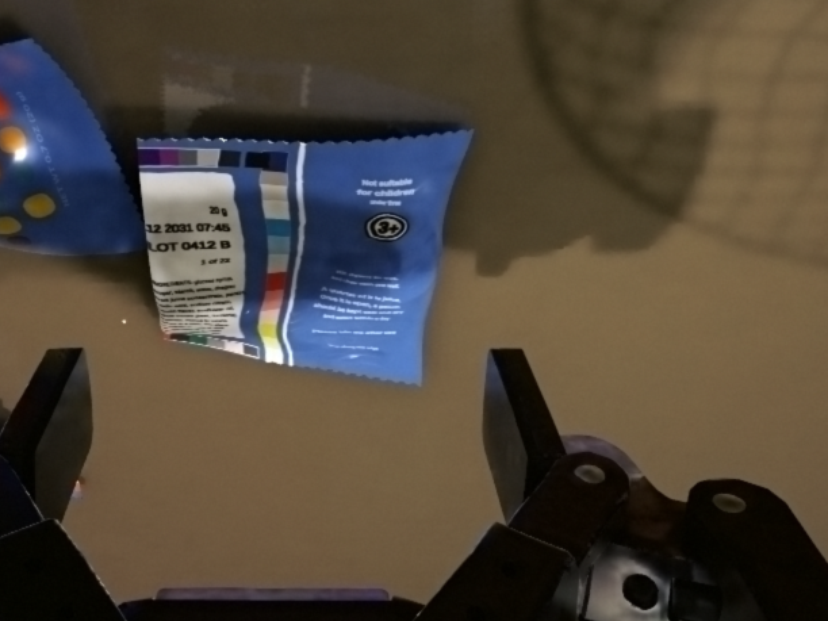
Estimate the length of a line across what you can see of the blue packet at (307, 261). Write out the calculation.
Actual size ≈ 6.6 cm
Opposite edges: (150, 266), (439, 257)
Size in pixels = sqrt((439 - 150)^2 + (266 - 257)^2) = 289 px
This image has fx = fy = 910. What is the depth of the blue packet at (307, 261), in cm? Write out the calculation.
Distance from the camera = focal length * actual size / size in pixels = 910 * 6.6 / 289 = 20.8 cm
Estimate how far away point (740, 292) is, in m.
0.23
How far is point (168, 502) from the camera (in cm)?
30.9
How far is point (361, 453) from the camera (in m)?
0.28
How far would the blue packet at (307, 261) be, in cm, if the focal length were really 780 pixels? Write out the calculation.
Distance from the camera = focal length * actual size / size in pixels = 780 * 6.6 / 289 = 17.8 cm
